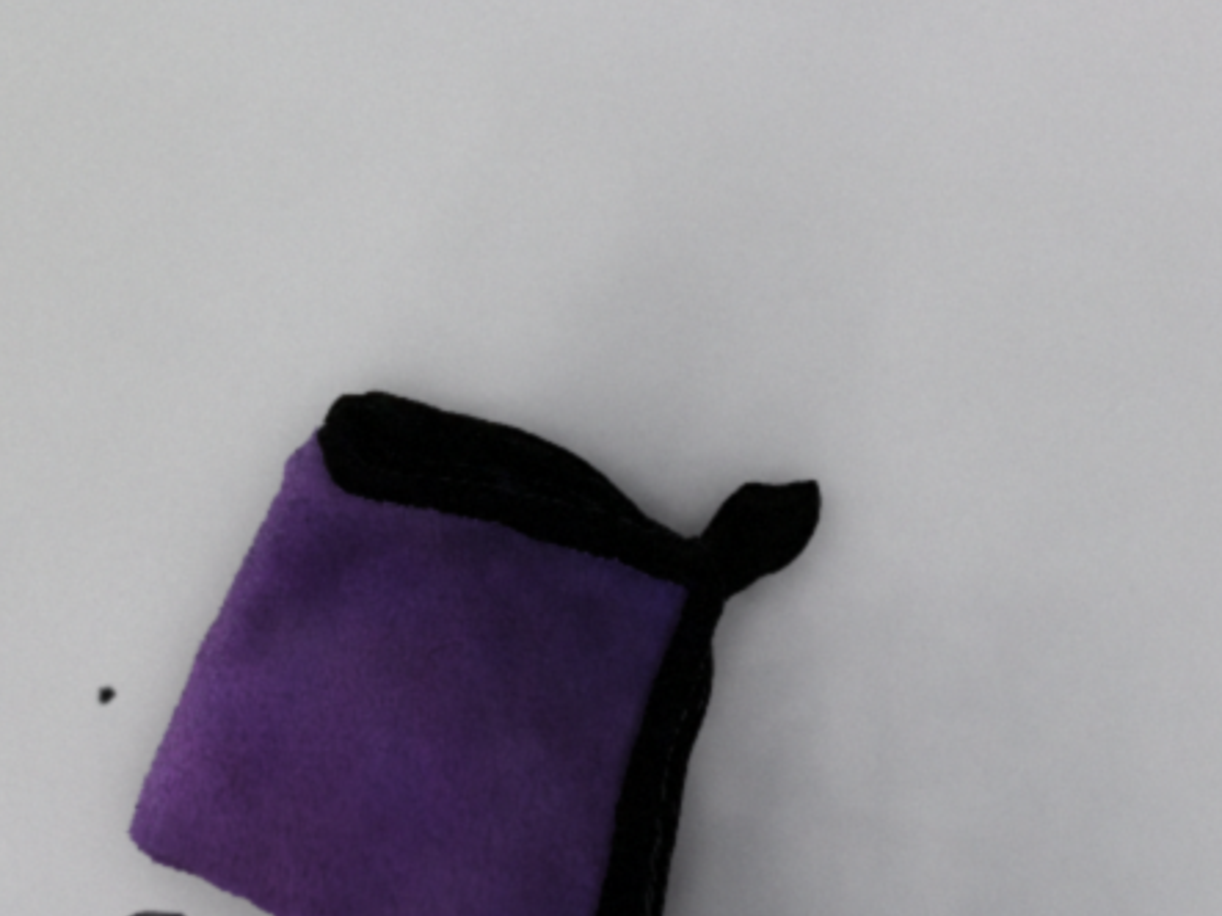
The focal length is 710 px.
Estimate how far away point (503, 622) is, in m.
0.16
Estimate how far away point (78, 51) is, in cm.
23.2
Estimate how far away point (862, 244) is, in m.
0.21
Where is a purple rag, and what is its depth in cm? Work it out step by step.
Position in the image: (481, 633)
Edges: (218, 614), (683, 782)
Span in the image = sqrt((683 - 218)^2 + (782 - 614)^2) = 494 px
True span ≈ 11.0 cm
Distance from the camera = focal length * true span / span in the image = 710 * 11.0 / 494 = 15.8 cm
